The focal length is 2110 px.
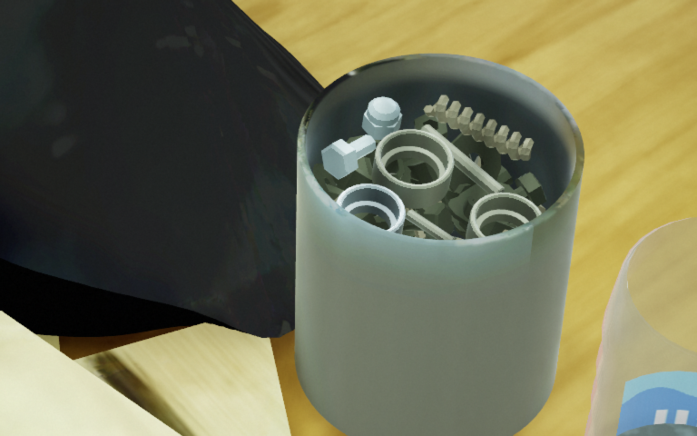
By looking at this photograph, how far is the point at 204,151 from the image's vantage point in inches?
34.15

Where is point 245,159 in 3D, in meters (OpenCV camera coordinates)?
(-0.043, -0.024, 0.876)

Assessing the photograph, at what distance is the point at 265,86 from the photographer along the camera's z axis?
0.901 metres

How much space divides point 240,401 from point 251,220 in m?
0.082

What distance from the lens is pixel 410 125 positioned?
83.8 cm

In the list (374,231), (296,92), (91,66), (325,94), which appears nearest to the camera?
(374,231)

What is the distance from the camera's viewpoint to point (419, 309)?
30.12 inches

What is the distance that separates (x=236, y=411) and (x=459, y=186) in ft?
0.405

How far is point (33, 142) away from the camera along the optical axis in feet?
2.787

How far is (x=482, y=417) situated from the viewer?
81.1 cm

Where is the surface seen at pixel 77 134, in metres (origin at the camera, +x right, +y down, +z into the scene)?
(-0.109, -0.034, 0.852)

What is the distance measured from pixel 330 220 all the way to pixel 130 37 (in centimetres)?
15.9

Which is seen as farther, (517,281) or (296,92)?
(296,92)

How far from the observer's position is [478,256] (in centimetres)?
74.8

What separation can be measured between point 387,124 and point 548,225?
0.083 metres

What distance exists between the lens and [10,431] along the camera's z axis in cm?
79.5

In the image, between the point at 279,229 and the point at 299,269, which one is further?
the point at 279,229

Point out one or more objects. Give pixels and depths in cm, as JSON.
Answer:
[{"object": "short hex bolt", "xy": [338, 156], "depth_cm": 78.8}, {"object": "beige-grey metal bush", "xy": [385, 150], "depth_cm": 79.8}, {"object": "silvery metal bush", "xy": [359, 199], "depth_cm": 78.3}, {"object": "thin metal pin", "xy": [418, 221], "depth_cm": 78.2}, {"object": "beige-grey spring", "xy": [514, 150], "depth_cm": 80.4}]
